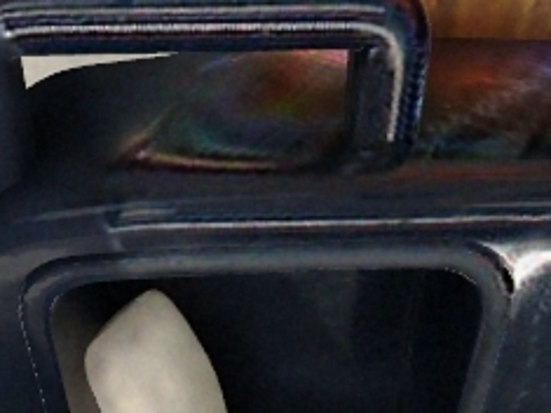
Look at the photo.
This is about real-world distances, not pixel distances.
the point at (249, 205)–the point at (193, 170) distance: 1.0 centimetres
the point at (43, 19) camera range: 10.0 centimetres
depth reading for the point at (249, 205): 11.2 centimetres
distance camera to the point at (472, 177): 11.2 centimetres
range the point at (43, 19) to the point at (472, 177): 6.3 centimetres
